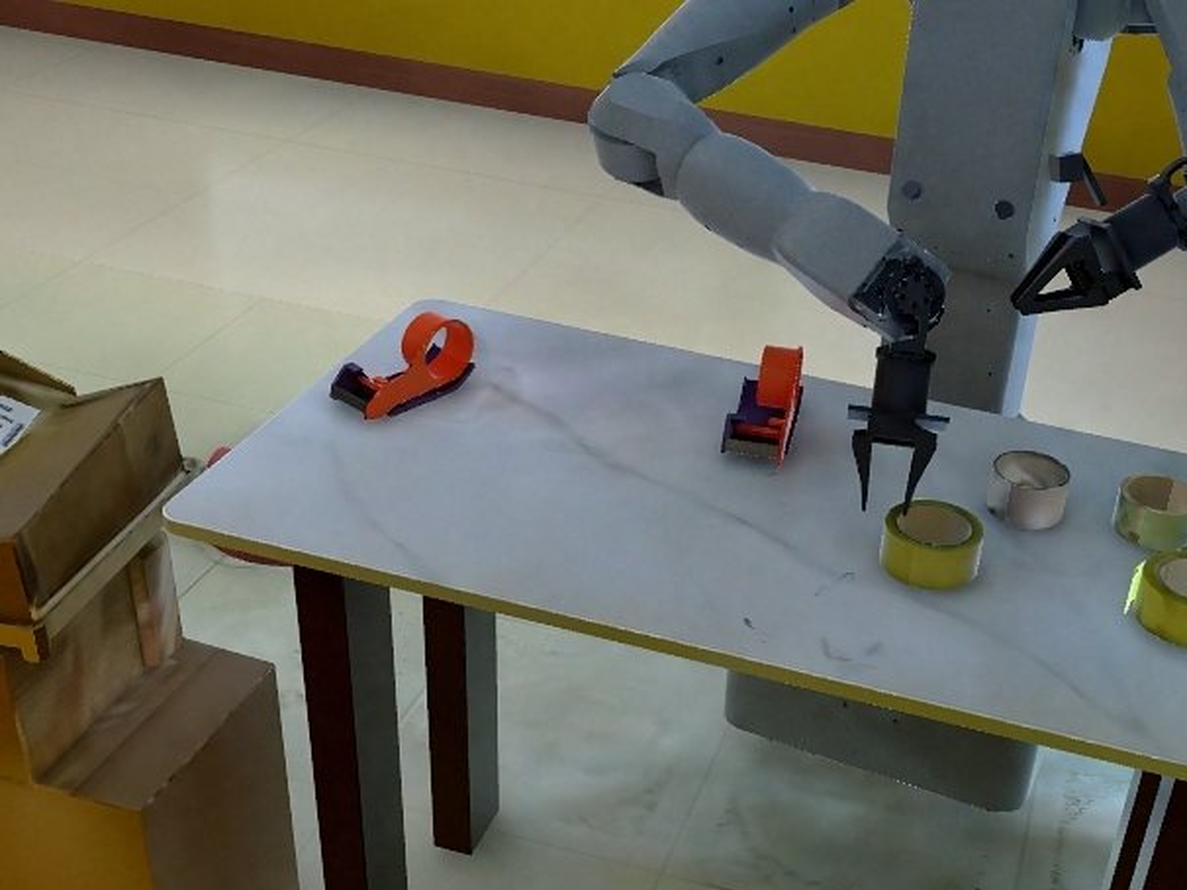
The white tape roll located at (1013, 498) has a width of 8 centimetres.
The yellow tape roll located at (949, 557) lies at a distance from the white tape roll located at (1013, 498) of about 16 centimetres.
